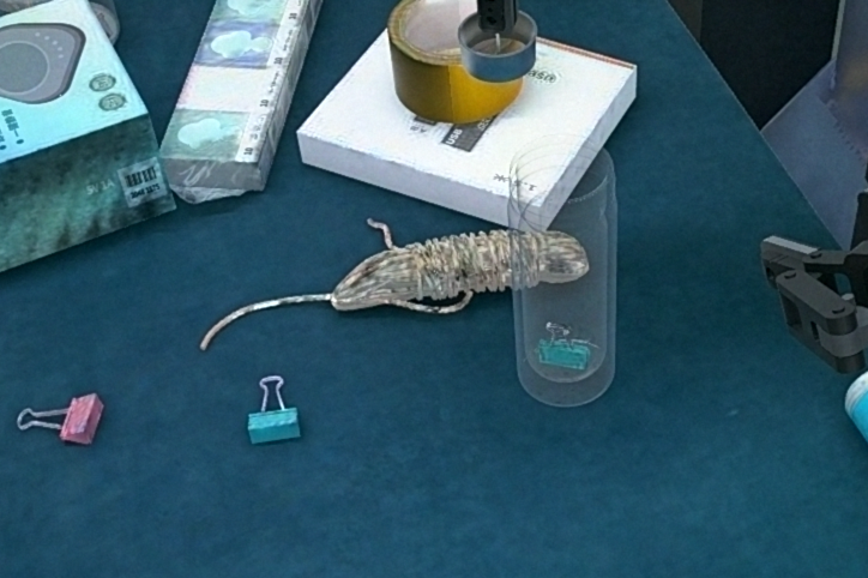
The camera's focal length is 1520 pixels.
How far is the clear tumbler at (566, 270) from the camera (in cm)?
94.1
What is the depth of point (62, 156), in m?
1.08
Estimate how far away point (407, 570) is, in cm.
94.7
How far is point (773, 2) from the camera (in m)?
1.45
